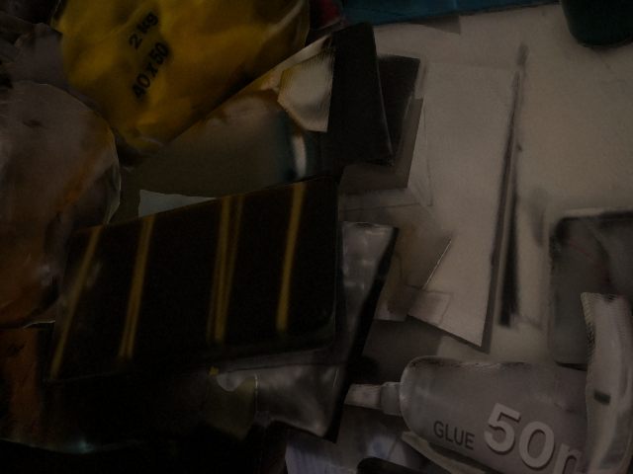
**Does the spot at pixel (450, 407) appear closer to the camera than the white card seen at (455, 181) in this picture? (Y/N)**
Y

**How far away does the black gold-striped rectangle seen at (147, 318) sit from the point where this was shot?**
Looks like 328 mm.

**I want to know how far the spot at pixel (218, 142) is from the camera.**
Estimated at 393 mm.

**Where along the depth axis is the spot at pixel (193, 455), counting from the camera?**
Depth: 299 mm.

**What distance is the spot at pixel (527, 375) from the camera at?**
The camera is 299 mm from the spot at pixel (527, 375).

**What's the depth of the spot at pixel (422, 161) in this frame?**
The spot at pixel (422, 161) sits about 396 mm away.

**I want to know how far the spot at pixel (111, 396) is from the camera.**
About 317 mm.

**Work out how far the spot at pixel (424, 160) is from the camera's viewpoint.**
Close to 396 mm.

